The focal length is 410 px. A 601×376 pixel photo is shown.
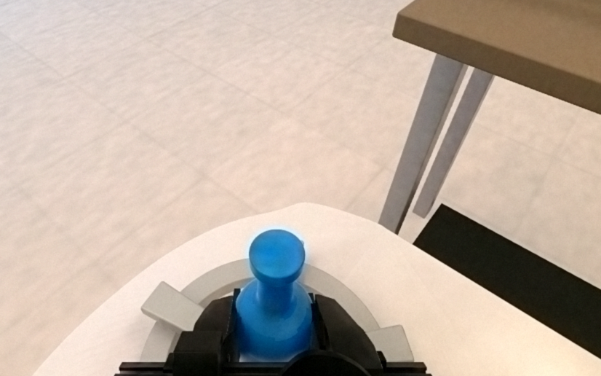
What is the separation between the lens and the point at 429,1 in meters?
0.308

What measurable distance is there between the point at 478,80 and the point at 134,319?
0.627 meters

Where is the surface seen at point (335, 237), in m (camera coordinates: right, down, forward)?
(0.022, 0.033, 0.279)

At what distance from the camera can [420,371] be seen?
0.139m

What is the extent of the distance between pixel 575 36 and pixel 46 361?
0.377m

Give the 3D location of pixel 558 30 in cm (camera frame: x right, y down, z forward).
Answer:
(17.2, -10.6, 28.7)

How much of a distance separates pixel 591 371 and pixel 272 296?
0.201m

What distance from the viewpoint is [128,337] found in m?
0.225

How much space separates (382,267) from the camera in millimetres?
267

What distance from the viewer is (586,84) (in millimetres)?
255

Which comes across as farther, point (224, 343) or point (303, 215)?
point (303, 215)

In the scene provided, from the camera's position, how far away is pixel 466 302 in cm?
25.7

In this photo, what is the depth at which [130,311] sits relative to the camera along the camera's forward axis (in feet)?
0.769

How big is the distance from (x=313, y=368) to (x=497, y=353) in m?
0.162

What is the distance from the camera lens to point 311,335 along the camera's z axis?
156 millimetres

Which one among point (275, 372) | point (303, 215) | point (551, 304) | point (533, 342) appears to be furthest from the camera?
point (551, 304)

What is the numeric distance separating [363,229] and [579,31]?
197 mm

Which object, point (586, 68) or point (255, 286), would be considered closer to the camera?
point (255, 286)

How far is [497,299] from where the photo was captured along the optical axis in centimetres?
26.0

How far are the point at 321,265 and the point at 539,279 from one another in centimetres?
75.0

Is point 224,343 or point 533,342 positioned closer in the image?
point 224,343

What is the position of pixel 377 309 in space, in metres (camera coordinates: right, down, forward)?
(0.043, 0.071, 0.249)

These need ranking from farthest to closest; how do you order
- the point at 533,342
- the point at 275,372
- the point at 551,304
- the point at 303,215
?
the point at 551,304, the point at 303,215, the point at 533,342, the point at 275,372
